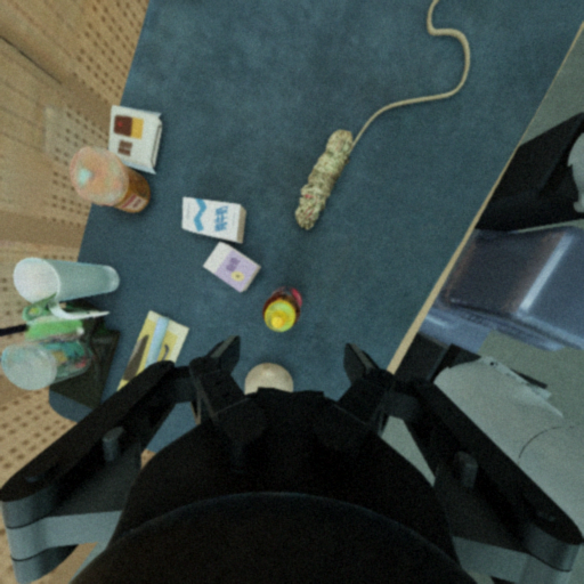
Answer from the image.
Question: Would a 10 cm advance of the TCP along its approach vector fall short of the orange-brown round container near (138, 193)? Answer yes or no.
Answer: yes

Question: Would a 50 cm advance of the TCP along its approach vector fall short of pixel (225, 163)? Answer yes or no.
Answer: no

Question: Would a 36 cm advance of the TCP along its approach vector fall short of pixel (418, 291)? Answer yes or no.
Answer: no

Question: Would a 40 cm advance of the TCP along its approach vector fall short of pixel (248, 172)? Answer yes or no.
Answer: no

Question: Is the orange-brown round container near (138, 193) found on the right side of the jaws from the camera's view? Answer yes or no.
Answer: no

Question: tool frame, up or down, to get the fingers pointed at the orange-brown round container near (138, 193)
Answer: up

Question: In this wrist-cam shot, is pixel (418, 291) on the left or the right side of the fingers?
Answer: right

